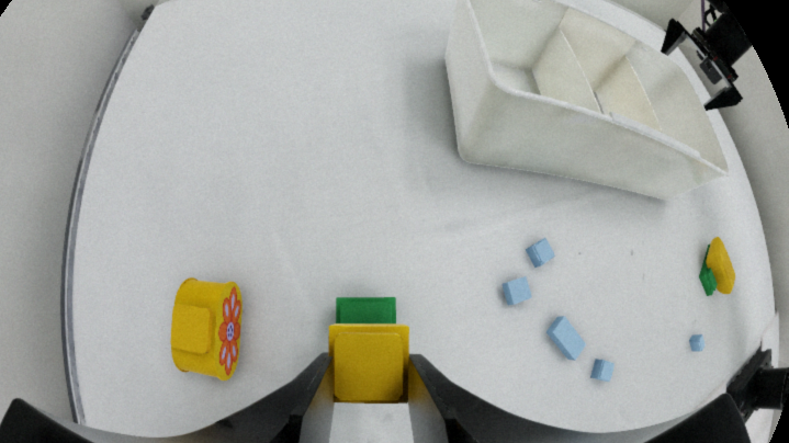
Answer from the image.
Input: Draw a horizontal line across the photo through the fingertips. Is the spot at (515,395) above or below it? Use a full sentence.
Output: The spot at (515,395) appears below the fingertips in the photo.
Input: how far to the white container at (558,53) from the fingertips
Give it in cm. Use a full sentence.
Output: From the end effector fingertips to the white container it is 29.0 centimetres.
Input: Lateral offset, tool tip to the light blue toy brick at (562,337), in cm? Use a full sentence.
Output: To be in line with the light blue toy brick at (562,337), the fingertips should slide 13.9 centimetres right.
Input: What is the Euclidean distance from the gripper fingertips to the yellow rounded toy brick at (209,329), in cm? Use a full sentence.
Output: The straight-line distance between the gripper tips and the yellow rounded toy brick at (209,329) is 9.6 centimetres.
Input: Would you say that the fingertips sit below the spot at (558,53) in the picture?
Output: Yes.
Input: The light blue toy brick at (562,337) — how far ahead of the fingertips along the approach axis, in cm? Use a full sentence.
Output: The approach-axis offset between the TCP and the light blue toy brick at (562,337) is 3.6 centimetres.
